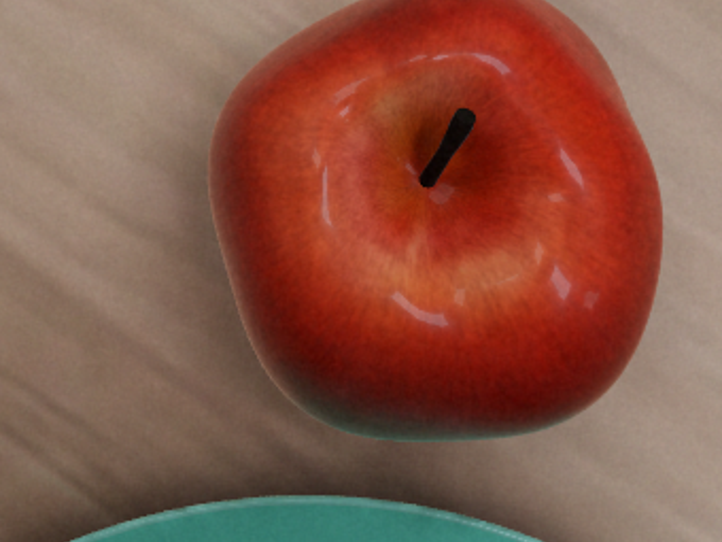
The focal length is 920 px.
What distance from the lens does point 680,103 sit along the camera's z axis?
0.194 meters

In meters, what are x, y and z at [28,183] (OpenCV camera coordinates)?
(-0.069, -0.018, 0.195)

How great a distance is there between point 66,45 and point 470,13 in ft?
0.344

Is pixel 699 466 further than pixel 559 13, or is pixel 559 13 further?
pixel 699 466

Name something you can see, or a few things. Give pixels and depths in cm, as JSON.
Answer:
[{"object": "red apple", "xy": [463, 251], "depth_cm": 12.7}]

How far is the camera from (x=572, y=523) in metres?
0.190

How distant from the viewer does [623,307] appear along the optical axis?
0.408ft

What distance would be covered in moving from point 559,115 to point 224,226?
0.051m

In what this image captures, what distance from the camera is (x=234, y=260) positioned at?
0.136 metres

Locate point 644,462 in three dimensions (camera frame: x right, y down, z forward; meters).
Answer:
(0.059, 0.040, 0.191)

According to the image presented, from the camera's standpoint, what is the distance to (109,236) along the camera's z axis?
0.194 meters

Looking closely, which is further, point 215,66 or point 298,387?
point 215,66

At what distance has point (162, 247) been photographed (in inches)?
7.62

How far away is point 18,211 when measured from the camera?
19.4cm

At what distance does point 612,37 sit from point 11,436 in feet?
0.495

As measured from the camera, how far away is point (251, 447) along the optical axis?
192 millimetres
